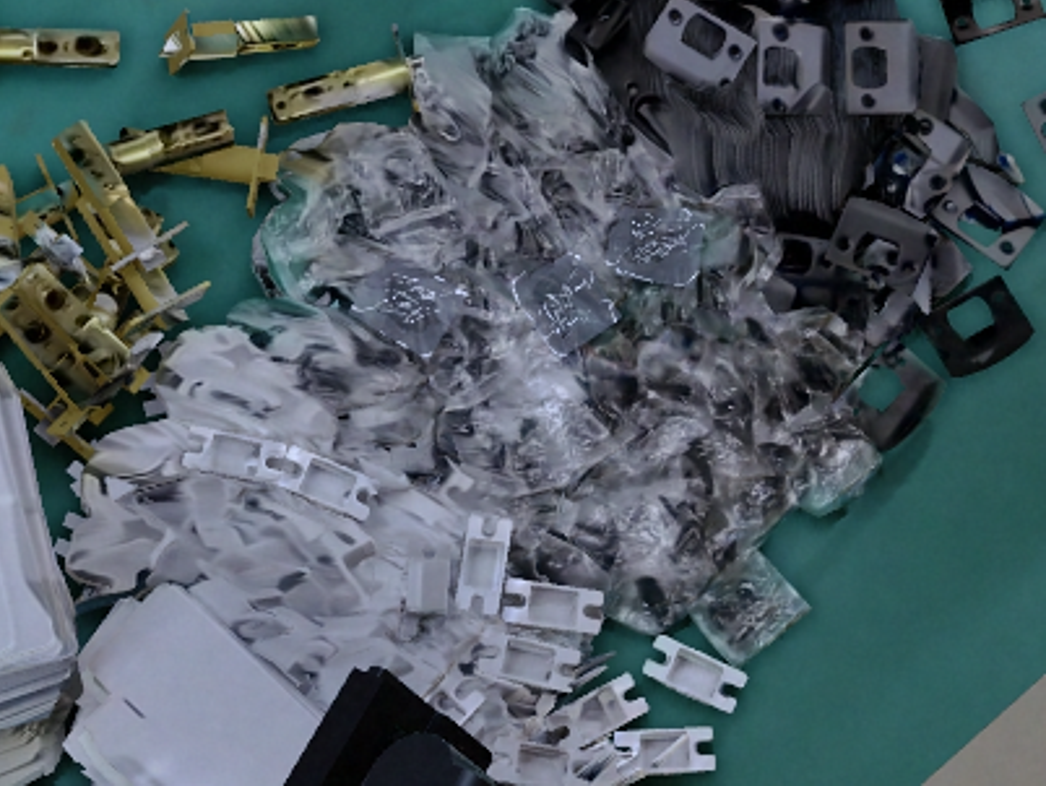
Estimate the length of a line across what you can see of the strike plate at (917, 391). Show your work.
Real size ≈ 4.7 cm
Edges: (864, 369), (920, 426)
Apparent size = √((920 − 864)² + (426 − 369)²) = 80 px
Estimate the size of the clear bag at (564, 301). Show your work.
Real size ≈ 5.1 cm
Edges: (541, 268), (590, 339)
Apparent size = √((590 − 541)² + (339 − 268)²) = 86 px
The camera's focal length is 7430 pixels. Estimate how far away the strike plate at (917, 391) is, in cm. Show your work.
Distance = focal length × real size / apparent size = 7430 × 4.7 / 80 = 436.5 cm
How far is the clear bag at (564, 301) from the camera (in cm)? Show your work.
Distance = focal length × real size / apparent size = 7430 × 5.1 / 86 = 440.6 cm
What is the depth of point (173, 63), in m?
4.416
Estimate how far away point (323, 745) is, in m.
3.923
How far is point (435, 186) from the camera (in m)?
4.362
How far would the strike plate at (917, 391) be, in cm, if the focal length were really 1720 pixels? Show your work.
Distance = focal length × real size / apparent size = 1720 × 4.7 / 80 = 101.0 cm
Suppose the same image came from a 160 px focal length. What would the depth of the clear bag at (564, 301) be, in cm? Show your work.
Distance = focal length × real size / apparent size = 160 × 5.1 / 86 = 9.5 cm
